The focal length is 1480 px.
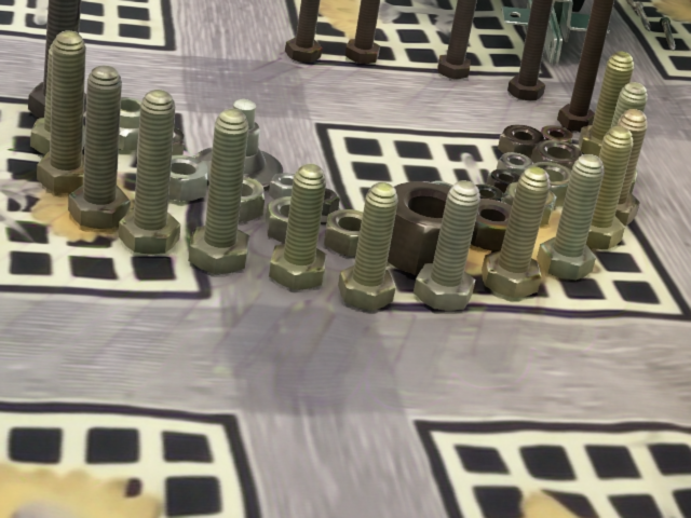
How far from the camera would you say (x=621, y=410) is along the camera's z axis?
1.555 ft

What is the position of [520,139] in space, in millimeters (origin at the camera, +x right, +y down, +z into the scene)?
(72, -49, 602)

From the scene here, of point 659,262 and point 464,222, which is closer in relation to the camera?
point 464,222

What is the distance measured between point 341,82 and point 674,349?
0.210 meters

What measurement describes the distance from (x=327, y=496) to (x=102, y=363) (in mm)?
86

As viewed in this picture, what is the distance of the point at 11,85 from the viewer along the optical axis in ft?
1.955

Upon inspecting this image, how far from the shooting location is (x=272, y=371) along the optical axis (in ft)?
1.527

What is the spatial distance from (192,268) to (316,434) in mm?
90

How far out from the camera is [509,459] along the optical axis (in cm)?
44.7

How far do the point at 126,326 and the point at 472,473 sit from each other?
121mm

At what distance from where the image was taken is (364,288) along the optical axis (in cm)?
49.5

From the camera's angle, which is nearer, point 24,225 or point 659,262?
point 24,225

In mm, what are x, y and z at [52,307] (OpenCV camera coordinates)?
(-95, 16, 477)

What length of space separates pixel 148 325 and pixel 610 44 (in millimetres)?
327

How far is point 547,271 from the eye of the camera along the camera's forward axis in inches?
20.95

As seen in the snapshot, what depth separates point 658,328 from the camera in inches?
20.24

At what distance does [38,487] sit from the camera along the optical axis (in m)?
0.406

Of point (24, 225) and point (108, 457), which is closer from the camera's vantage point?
point (108, 457)

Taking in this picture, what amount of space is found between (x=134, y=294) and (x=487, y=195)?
0.502 feet

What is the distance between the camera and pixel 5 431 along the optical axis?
1.387 ft

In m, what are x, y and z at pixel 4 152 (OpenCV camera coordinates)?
(-0.128, -0.040, 0.552)

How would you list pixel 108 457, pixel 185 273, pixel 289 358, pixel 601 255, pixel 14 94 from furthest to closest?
1. pixel 14 94
2. pixel 601 255
3. pixel 185 273
4. pixel 289 358
5. pixel 108 457

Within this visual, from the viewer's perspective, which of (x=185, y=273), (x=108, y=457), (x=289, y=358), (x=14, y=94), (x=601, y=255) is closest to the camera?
(x=108, y=457)
